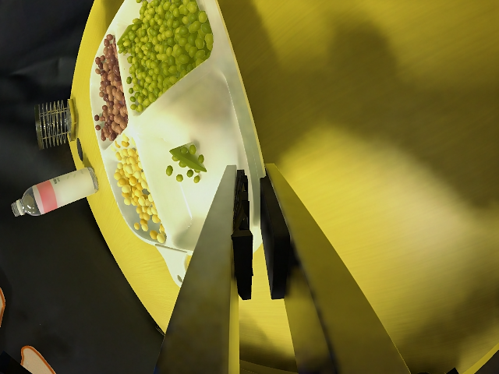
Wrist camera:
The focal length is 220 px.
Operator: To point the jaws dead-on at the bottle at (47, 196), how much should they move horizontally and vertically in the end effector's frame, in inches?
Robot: To aim the arm at the bottle at (47, 196), jog it 14.6 inches left and 3.4 inches down.
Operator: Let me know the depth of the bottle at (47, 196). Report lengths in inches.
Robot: The depth of the bottle at (47, 196) is 11.0 inches.
